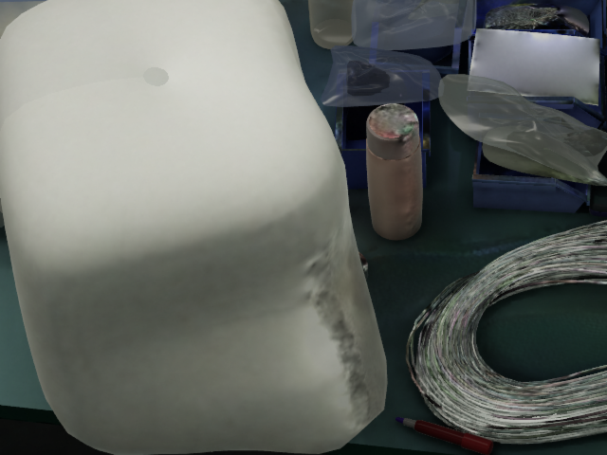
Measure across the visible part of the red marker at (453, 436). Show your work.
Physical span ≈ 12.7 cm
Endpoints: (395, 418), (492, 448)
Span in pixels = √((492 − 395)² + (448 − 418)²) = 102 px
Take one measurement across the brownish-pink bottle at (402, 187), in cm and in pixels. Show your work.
Physical span ≈ 7.0 cm
Endpoints: (368, 189), (422, 187)
Span in pixels = √((422 − 368)² + (189 − 187)²) = 54 px
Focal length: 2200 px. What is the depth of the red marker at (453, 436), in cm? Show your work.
Depth = focal length × physical span ÷ span in pixels = 2200 × 12.7 ÷ 102 = 273.9 cm
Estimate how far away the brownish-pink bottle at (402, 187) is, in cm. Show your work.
Depth = focal length × physical span ÷ span in pixels = 2200 × 7.0 ÷ 54 = 285.2 cm
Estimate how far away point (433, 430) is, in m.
2.665
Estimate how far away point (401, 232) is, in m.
2.870
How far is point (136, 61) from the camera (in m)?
2.522
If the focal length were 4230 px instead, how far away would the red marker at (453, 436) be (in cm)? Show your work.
Depth = focal length × physical span ÷ span in pixels = 4230 × 12.7 ÷ 102 = 526.7 cm
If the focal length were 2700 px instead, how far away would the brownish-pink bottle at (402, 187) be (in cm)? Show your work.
Depth = focal length × physical span ÷ span in pixels = 2700 × 7.0 ÷ 54 = 350.0 cm
